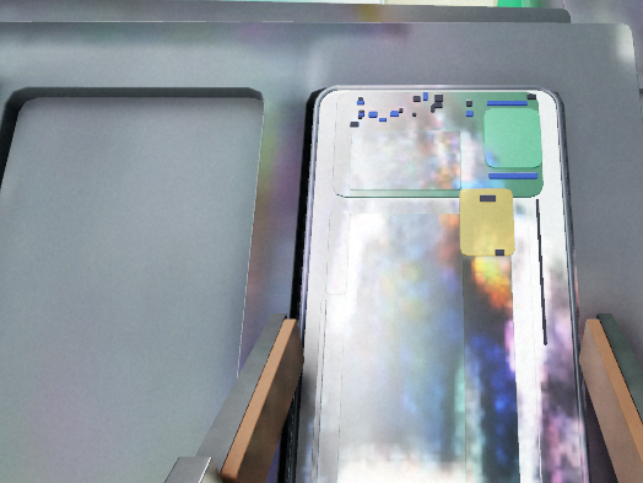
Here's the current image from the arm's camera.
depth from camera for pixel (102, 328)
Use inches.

6.7 inches

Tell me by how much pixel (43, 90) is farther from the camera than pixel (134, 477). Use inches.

1.7 inches

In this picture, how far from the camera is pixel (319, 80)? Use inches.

6.8 inches

